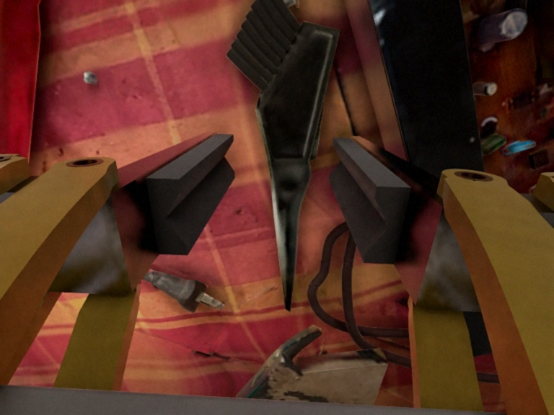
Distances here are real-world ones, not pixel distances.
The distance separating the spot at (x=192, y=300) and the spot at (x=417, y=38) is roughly 0.165 m.
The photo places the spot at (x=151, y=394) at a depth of 0.018 m.
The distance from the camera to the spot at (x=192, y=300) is 0.169 m.
